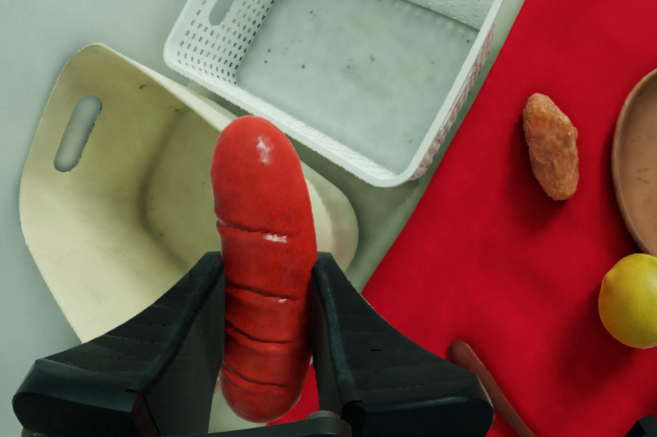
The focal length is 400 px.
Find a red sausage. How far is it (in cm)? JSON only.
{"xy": [250, 368], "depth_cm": 10.2}
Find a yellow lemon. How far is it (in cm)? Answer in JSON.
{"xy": [629, 308], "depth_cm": 16.4}
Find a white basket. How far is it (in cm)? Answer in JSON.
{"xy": [379, 100], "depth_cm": 29.4}
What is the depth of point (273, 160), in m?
0.102
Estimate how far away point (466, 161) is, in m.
0.247
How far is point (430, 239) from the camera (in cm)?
25.2
